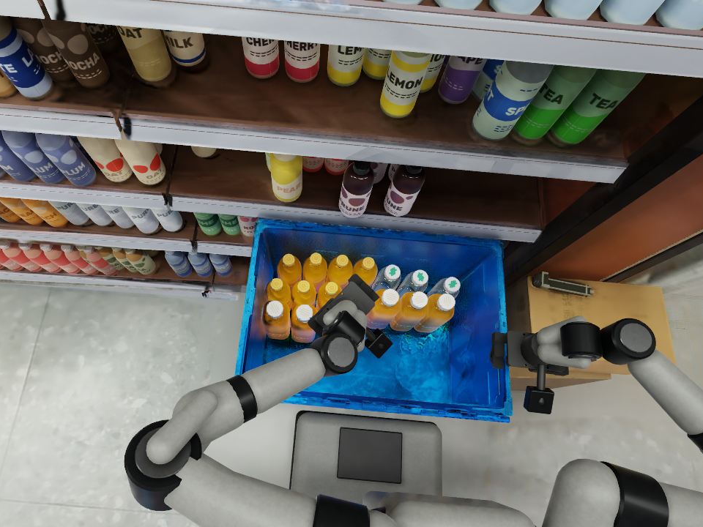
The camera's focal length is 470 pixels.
Find the depth of the yellow drink bottle at pixel (287, 183). Tell me briefly. Answer: 101.4 cm from the camera.
Depth reading at the prune juice bottle at pixel (354, 179)? Tell me briefly. Answer: I'd say 95.5 cm.
Distance of the latte drink bottle at pixel (16, 58) from camera < 160 cm? Answer: Yes.
For my depth test, please say which of the point at (205, 160) and the point at (147, 353) is the farther object. Tell me briefly. Answer: The point at (147, 353) is deeper.
Distance of the point at (577, 155) from the lens? Tell me briefly. Answer: The depth is 84.2 cm.
